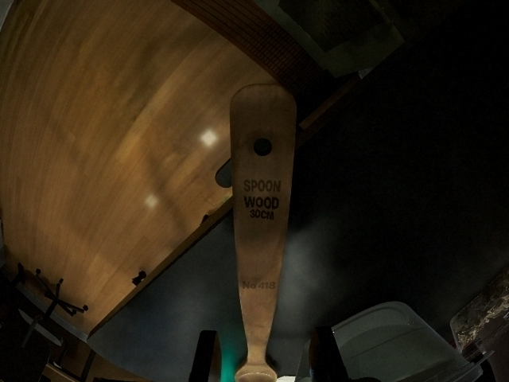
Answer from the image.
distance, fingertips to the spot at pixel column 238, row 318:
0.059 metres.
distance, fingertips to the wooden spoon:
0.087 metres.
distance, fingertips to the spot at pixel column 172, row 332:
0.110 metres.
distance, fingertips to the spot at pixel column 244, row 195:
0.064 metres.
